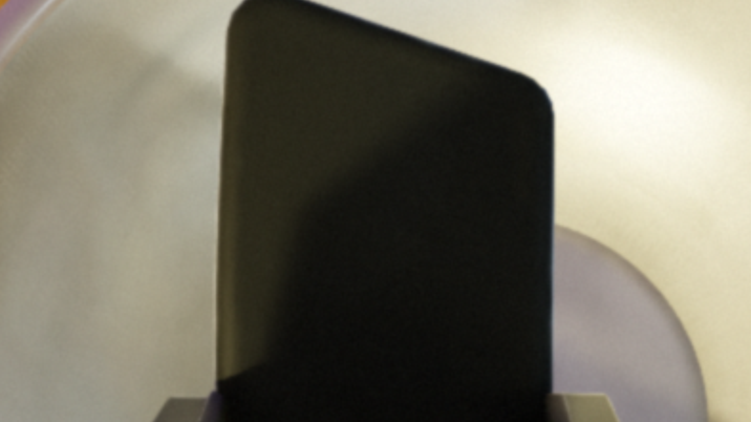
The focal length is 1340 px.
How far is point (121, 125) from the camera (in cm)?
26.9
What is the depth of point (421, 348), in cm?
14.1
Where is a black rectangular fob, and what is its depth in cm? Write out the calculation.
Pixel: (411, 338)
Edges: (214, 299), (554, 299)
Size in pixels = 554 − 214 = 340 px
Physical size ≈ 3.6 cm
Distance = focal length × physical size / size in pixels = 1340 × 3.6 / 340 = 14.2 cm
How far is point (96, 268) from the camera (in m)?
0.264
